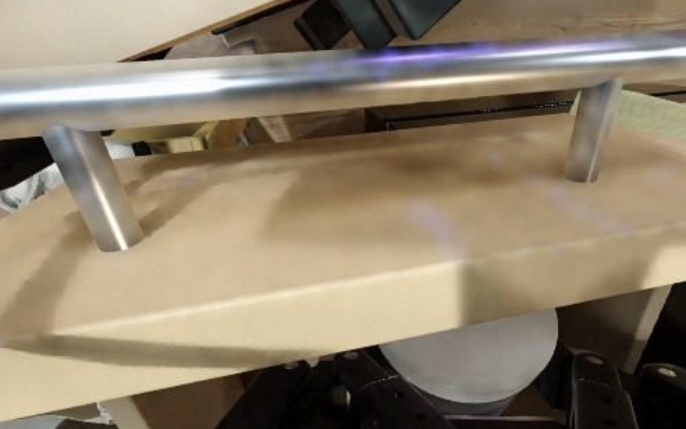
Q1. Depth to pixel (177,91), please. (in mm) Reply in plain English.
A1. From the viewpoint of this photo, pixel (177,91) is 73 mm away.

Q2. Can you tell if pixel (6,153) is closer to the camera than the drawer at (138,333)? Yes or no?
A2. no

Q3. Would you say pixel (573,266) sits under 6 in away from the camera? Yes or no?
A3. yes

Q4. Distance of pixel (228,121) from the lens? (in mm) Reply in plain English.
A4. Pixel (228,121) has a depth from the camera of 547 mm.

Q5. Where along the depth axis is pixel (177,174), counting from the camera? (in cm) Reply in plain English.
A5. The camera is separated from pixel (177,174) by 13.8 cm.

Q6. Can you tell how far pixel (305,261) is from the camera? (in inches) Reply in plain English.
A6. Pixel (305,261) appears at a camera distance of 2.9 in.

